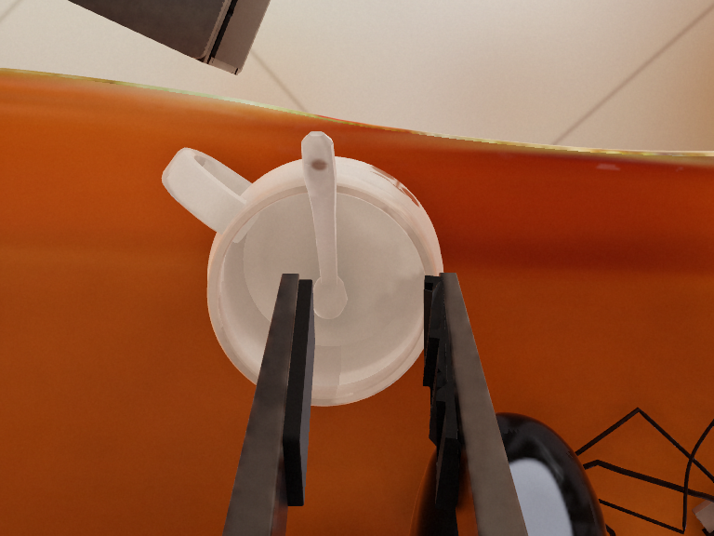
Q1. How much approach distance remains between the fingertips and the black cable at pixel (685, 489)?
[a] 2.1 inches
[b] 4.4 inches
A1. a

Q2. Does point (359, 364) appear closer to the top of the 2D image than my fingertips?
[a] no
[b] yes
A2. a

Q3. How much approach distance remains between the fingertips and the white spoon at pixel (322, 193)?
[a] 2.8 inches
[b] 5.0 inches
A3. a

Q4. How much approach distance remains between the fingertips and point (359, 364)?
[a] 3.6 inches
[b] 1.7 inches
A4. a

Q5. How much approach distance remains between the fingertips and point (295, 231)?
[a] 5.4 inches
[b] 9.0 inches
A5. a

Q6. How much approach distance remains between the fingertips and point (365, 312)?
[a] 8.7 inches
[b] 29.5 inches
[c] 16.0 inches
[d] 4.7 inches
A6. d

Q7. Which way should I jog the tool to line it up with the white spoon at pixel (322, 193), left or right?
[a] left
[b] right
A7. a

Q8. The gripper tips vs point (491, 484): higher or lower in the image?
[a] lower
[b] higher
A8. b

